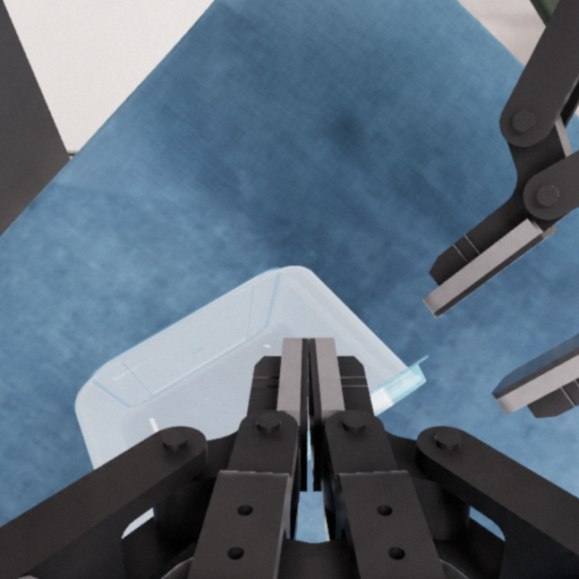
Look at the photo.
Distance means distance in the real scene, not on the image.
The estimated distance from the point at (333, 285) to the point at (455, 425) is ten centimetres.
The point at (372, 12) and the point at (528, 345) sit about twenty centimetres from each other.
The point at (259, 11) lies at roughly thirty-four centimetres from the camera.
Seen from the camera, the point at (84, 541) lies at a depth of eleven centimetres.
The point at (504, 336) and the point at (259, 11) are twenty-one centimetres apart.
